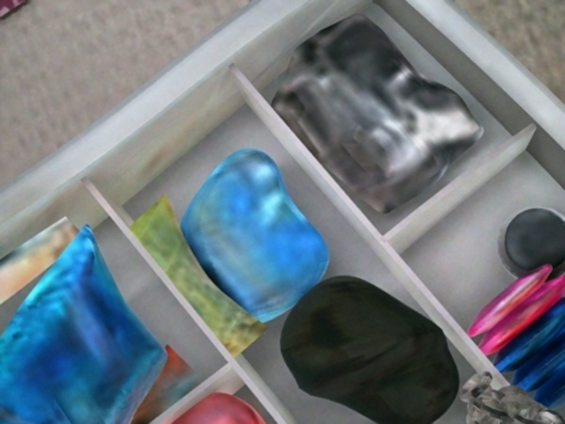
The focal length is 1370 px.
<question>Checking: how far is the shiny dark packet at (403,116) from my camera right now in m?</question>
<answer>0.345 m</answer>
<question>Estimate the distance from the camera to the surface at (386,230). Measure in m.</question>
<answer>0.353 m</answer>
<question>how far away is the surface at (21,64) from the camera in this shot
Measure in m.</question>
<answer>0.574 m</answer>
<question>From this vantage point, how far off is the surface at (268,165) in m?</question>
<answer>0.328 m</answer>
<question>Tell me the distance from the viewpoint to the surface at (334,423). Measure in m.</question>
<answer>0.345 m</answer>
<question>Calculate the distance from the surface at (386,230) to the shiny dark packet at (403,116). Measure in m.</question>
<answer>0.030 m</answer>
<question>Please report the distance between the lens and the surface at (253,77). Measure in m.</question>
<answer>0.350 m</answer>
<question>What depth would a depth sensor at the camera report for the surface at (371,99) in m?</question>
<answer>0.347 m</answer>
